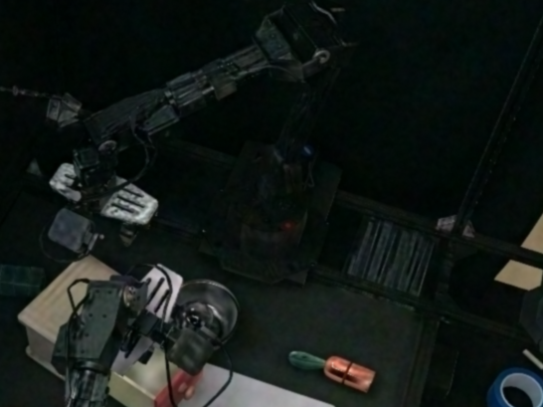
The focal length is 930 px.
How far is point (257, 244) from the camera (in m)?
1.522
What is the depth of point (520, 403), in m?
1.719
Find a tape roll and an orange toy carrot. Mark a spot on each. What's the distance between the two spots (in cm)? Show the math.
Tape roll: at (506, 377), depth ~ 169.1 cm
Orange toy carrot: at (337, 369), depth ~ 144.9 cm
Gap in the image plane ~ 32.5 cm
Depth gap = 169.1 - 144.9 = 24.2 cm
Total distance = sqrt(gap in the image plane**2 + depth gap**2) = sqrt(32.5**2 + 24.2**2) = 40.5 cm
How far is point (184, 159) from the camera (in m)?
1.690
